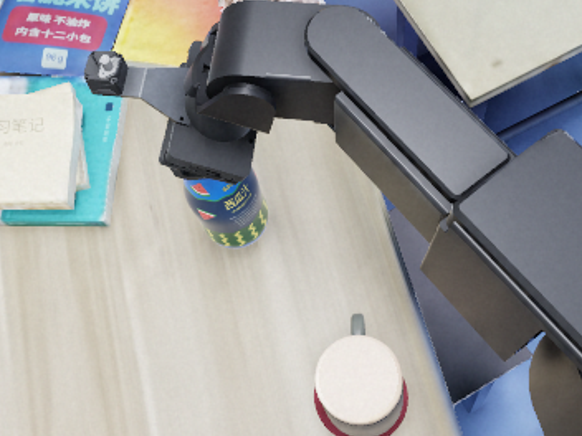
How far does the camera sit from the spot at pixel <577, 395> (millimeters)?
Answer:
421
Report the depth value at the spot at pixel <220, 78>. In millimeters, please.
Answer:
512
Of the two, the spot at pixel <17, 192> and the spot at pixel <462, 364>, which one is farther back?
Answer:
spot at pixel <462, 364>
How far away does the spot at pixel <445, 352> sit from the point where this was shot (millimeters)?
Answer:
1112
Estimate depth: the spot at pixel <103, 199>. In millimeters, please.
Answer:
892
